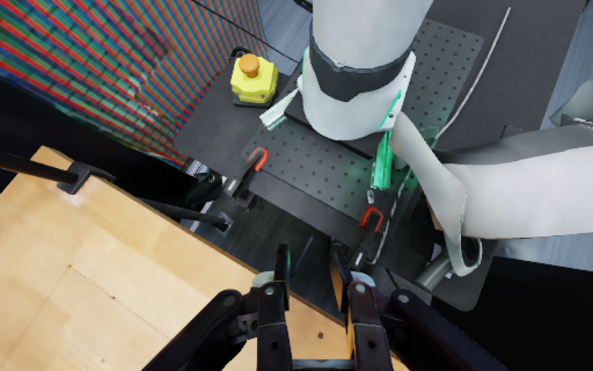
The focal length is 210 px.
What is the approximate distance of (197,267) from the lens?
0.34 meters

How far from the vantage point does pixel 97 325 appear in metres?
0.33

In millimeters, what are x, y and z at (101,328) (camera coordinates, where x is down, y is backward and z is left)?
(226, -331, 309)

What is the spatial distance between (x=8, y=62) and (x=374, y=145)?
32.62 inches

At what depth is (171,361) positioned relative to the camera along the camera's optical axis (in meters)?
0.07

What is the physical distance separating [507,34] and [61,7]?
3.371 ft

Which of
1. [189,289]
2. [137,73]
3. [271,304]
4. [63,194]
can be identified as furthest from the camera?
[137,73]

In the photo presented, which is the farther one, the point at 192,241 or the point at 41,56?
the point at 41,56

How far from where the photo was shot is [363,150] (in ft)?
1.12

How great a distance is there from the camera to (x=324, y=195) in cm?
36.5

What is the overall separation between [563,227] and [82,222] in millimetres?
611

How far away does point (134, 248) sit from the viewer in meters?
0.36

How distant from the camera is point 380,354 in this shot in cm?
7.1

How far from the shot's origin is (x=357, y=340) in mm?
75

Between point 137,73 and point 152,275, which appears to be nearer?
point 152,275

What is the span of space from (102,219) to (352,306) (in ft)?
1.54

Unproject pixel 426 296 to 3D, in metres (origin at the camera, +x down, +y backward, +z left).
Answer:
(0.566, -1.072, -0.667)
